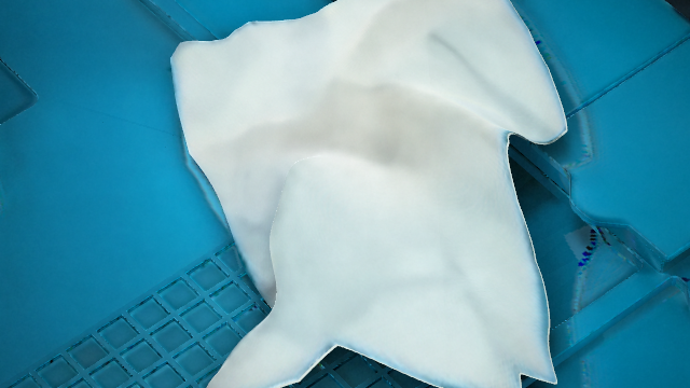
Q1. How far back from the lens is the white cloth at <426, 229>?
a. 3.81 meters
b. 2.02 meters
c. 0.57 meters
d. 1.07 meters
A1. c

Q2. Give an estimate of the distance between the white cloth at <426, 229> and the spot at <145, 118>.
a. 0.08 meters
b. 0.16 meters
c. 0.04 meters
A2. a

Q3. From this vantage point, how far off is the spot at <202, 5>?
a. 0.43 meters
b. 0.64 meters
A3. b

